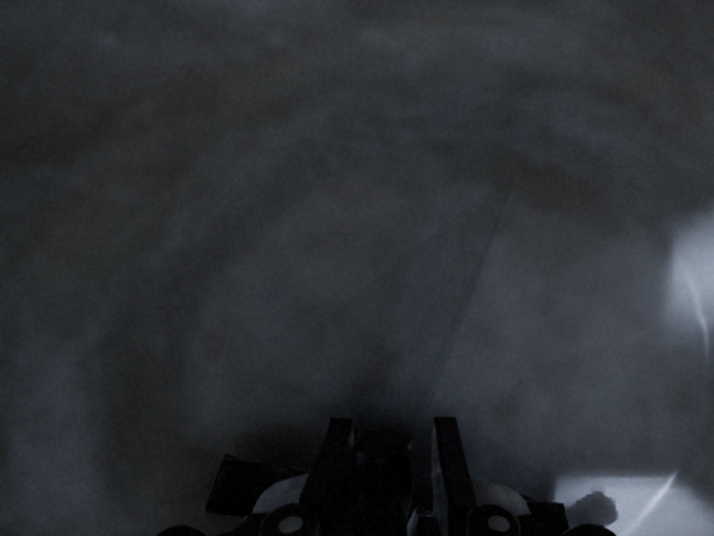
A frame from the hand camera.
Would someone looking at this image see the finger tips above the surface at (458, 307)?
No.
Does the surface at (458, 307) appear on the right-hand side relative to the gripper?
yes
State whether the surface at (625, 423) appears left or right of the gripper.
To line up with the surface at (625, 423), the gripper must shift right.
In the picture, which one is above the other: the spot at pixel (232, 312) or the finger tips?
The spot at pixel (232, 312) appears above the finger tips in the picture.
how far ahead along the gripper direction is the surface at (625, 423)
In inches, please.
In the pointing direction, the distance still to close between the jaws and the surface at (625, 423) is 0.3 in.
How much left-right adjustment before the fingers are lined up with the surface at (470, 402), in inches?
Lining my fingers up with the surface at (470, 402) takes a sideways move of 1.0 in right.
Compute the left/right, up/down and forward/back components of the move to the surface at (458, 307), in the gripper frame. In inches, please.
Using the gripper's own axes, the move from the fingertips to the surface at (458, 307) is 0.8 in right, 1.7 in up and 0.2 in forward.
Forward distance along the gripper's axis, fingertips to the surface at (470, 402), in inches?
Only counting the approach direction, the surface at (470, 402) is forward of the fingertip plane by 0.2 in.
